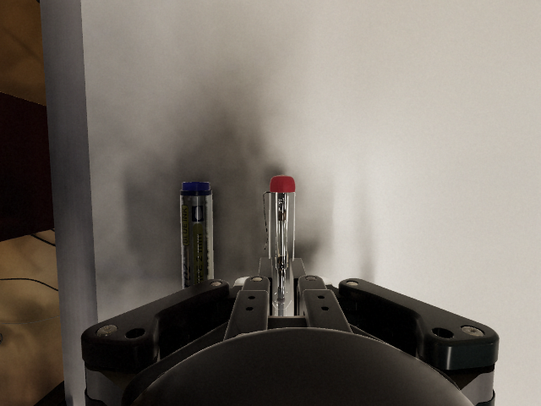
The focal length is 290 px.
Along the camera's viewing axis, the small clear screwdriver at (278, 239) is 17 centimetres out.
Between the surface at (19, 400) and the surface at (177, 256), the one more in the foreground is the surface at (177, 256).
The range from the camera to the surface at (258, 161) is 19 centimetres.
